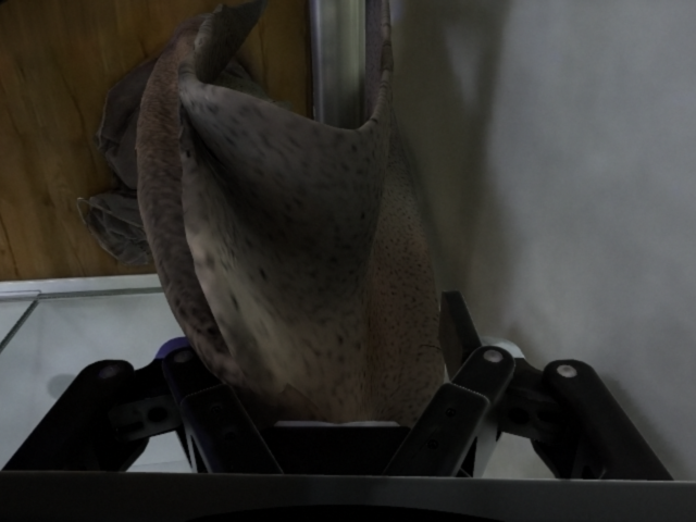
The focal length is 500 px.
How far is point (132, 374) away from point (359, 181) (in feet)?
0.270

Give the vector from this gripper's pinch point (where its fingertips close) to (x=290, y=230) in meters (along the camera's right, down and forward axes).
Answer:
(-0.013, -0.024, -0.053)

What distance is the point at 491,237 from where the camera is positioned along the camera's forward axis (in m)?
0.229

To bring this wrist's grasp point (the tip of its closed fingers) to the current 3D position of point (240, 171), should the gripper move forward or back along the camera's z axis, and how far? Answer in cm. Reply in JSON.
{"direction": "back", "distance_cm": 6.0}

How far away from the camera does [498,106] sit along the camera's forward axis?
0.214m

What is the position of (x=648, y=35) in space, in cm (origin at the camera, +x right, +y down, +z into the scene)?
(7.7, -5.8, 12.7)

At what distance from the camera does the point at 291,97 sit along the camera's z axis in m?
1.246

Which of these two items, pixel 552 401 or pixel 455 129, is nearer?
pixel 552 401

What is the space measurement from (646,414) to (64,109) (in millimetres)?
1354

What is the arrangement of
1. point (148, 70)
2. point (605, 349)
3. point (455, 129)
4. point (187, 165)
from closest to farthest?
1. point (187, 165)
2. point (605, 349)
3. point (455, 129)
4. point (148, 70)

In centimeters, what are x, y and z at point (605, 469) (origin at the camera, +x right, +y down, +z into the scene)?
(5.4, 4.4, 10.4)

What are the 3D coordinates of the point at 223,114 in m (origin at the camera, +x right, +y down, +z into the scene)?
(-0.032, -0.038, 0.130)

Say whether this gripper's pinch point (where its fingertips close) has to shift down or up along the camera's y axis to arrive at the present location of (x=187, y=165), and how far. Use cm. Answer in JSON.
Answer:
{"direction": "up", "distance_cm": 3.9}

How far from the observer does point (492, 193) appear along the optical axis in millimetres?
225

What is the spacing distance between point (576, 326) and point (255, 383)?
108 mm

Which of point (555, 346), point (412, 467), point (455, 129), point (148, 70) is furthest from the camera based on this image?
point (148, 70)

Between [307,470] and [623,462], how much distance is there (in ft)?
0.219

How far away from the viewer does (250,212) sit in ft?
0.437

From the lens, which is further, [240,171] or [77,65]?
[77,65]

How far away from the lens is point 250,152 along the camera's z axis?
0.130m

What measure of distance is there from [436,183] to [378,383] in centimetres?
13.5

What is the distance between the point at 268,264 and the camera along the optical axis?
0.450 feet

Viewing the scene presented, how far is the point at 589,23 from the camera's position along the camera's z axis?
0.493 ft

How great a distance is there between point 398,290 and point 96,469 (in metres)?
0.170

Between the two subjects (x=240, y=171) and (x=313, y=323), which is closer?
(x=240, y=171)

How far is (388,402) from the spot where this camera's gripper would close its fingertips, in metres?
0.056

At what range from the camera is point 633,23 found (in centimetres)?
13.2
